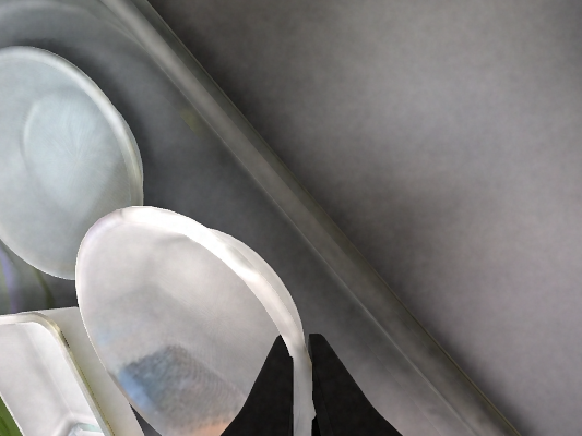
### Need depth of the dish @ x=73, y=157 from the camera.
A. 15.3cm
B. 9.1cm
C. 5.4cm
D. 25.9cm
A

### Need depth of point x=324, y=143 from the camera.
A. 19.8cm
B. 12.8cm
B

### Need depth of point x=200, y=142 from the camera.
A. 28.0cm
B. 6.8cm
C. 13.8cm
C

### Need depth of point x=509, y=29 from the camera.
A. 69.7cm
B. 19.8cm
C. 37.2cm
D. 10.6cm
D

